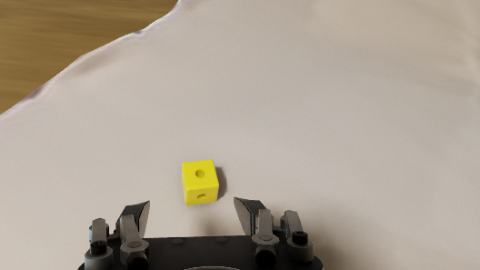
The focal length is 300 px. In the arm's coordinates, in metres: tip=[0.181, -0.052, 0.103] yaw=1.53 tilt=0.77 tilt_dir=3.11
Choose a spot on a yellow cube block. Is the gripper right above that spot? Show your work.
Yellow cube block: at (207, 185)
Where the gripper would land: (191, 247)
Offset right in the image ≈ 0.018 m
Offset up in the image ≈ 0.049 m
Image right, in the arm's axes = (cos(yaw), sin(yaw)) = (cos(1.53), sin(1.53)) = (0.041, 0.999)
Image up, in the arm's axes = (-sin(yaw), cos(yaw)) = (-0.999, 0.041)
Move = offset right × image right + offset up × image up = 0.018 × (0.041, 0.999) + 0.049 × (-0.999, 0.041) = (-0.048, 0.020) m
New position = tip + move = (0.181, -0.052) + (-0.048, 0.020) = (0.133, -0.032) m
Length of the move = √((-0.048)² + 0.020²) = 0.052 m
Lined up (within 0.02 m)? 0.052 ≥ 0.02, so no
